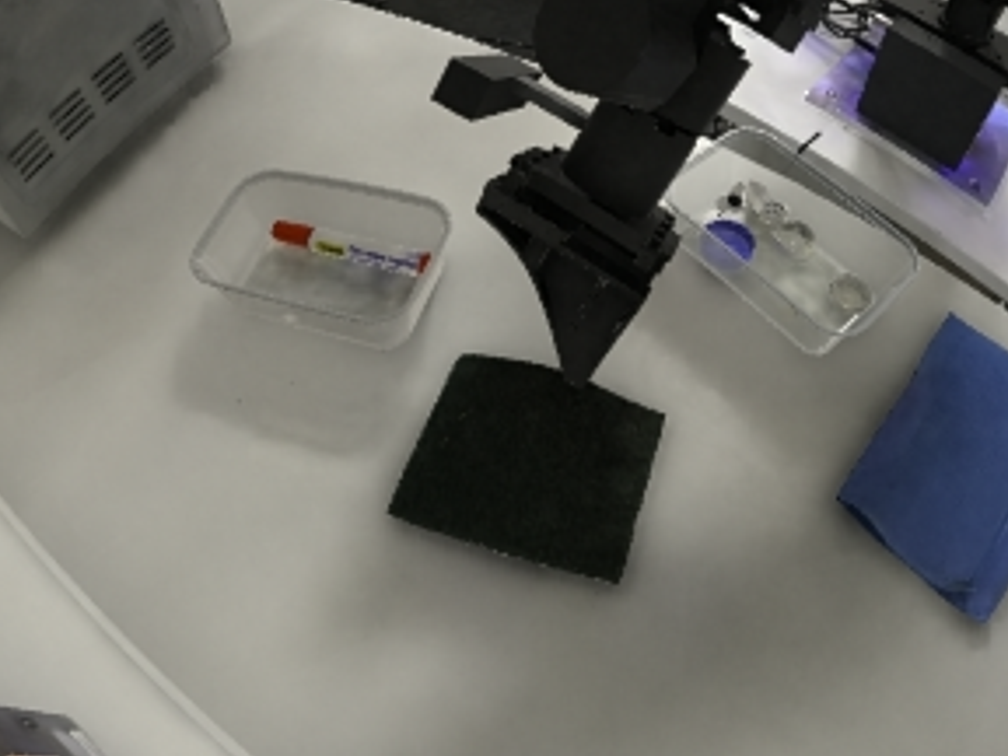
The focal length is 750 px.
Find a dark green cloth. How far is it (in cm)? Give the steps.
Position in the image: (533, 484)
Endpoints: (424, 427), (643, 497)
Apparent size = √((643 − 424)² + (497 − 427)²) = 230 px
Physical size ≈ 14.4 cm
Depth = focal length × physical size ÷ apparent size = 750 × 14.4 ÷ 230 = 47.0 cm
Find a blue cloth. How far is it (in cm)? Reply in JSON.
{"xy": [925, 498], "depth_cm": 44.4}
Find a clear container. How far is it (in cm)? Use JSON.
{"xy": [894, 271], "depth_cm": 48.1}
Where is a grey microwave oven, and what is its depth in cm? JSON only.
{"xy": [29, 29], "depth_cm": 41.1}
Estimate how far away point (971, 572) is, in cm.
42.2
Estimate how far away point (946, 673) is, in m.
0.413
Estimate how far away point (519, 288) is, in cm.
51.3
